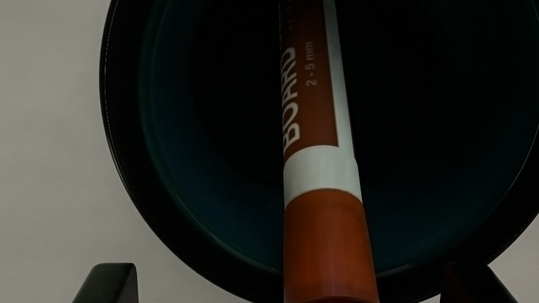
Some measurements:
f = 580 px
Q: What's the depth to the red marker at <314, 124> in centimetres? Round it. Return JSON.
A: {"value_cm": 14}
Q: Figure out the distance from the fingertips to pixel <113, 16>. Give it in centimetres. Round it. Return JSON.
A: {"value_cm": 7}
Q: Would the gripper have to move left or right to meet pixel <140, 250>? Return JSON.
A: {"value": "left"}
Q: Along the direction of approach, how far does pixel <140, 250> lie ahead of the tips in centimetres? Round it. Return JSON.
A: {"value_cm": 12}
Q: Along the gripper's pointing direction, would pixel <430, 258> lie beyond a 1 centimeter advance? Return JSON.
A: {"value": true}
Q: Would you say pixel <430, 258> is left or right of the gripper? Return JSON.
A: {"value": "right"}
